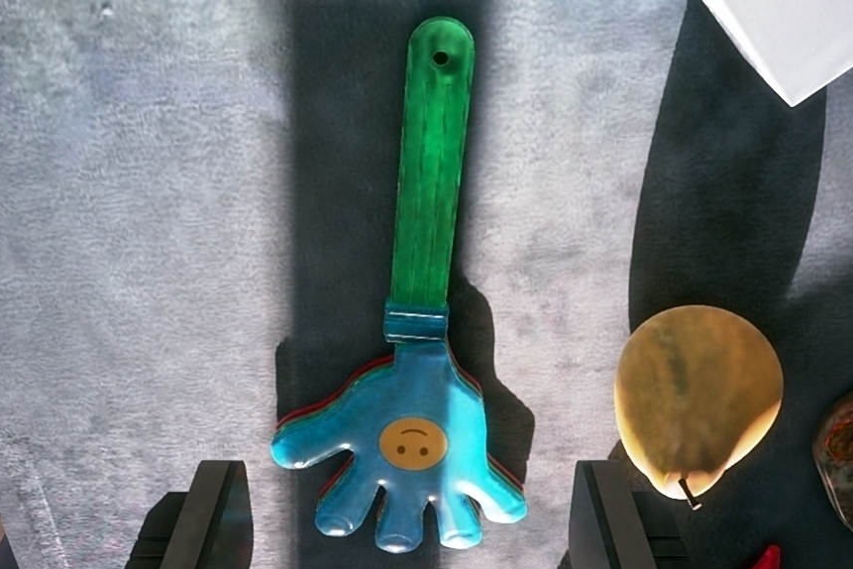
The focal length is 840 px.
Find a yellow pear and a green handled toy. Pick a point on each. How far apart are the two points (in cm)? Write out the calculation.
Yellow pear: pixel (693, 385), depth ≈ 33.6 cm
Green handled toy: pixel (407, 431), depth ≈ 40.2 cm
Difference across the image ≈ 11.8 cm
Depth difference = 40.2 - 33.6 = 6.6 cm
Distance = sqrt(difference across the image^2 + depth difference^2) = sqrt(11.8^2 + 6.6^2) = 13.5 cm
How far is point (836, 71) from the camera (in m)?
0.26
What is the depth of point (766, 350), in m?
0.36
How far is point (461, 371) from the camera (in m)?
0.40
